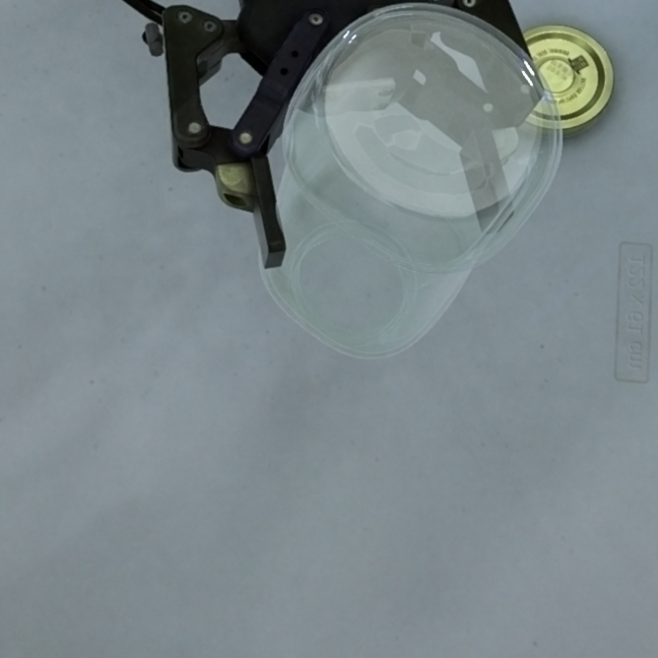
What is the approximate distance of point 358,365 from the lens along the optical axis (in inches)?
19.84

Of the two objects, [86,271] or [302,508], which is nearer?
[302,508]

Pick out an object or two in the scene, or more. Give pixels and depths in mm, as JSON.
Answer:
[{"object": "clear glass jar", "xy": [393, 171], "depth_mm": 278}]

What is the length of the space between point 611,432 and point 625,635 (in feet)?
0.325

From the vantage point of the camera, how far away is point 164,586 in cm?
48.6

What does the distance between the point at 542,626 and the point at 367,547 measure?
0.308ft

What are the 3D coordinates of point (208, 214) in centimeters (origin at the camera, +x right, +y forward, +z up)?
(-6.7, 53.0, 6.4)

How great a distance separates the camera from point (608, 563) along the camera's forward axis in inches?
18.58

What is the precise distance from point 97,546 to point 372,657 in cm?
15.1

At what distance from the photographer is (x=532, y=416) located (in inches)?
19.34

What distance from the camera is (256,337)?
51.2cm

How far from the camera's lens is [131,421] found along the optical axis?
50.6 centimetres

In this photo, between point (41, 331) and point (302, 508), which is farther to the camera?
point (41, 331)

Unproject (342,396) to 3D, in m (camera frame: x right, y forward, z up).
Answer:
(0.007, 0.501, -0.036)

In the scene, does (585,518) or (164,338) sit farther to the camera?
(164,338)

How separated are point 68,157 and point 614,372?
0.326 metres

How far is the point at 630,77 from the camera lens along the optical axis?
0.530m

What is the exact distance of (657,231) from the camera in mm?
509
